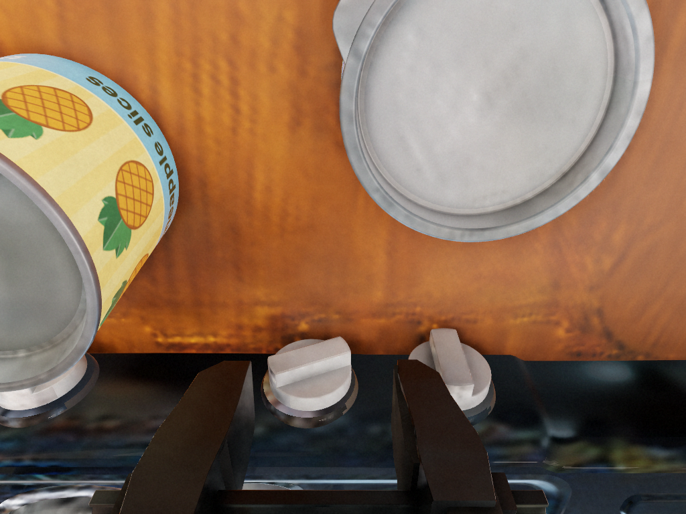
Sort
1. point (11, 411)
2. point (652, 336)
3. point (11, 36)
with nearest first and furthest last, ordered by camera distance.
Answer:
point (11, 36) → point (11, 411) → point (652, 336)

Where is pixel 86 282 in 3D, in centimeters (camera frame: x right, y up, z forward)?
(-5.1, -0.5, 9.0)

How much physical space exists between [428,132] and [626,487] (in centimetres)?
13.8

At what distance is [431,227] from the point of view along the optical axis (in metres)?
0.112

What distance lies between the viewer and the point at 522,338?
0.174 m

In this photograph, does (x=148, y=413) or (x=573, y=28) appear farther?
(x=148, y=413)

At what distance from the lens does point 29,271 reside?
0.097 metres

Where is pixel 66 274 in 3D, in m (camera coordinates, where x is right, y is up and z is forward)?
(-0.059, -0.004, 0.097)

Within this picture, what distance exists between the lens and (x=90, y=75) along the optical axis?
0.118 meters

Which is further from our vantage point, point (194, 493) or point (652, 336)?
point (652, 336)

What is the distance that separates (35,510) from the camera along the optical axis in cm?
15.2

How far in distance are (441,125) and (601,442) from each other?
119mm

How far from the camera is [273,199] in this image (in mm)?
142

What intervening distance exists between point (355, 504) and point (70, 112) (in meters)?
0.107

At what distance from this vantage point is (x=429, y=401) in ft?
0.376

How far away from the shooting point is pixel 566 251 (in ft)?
0.503

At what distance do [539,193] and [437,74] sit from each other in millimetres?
41
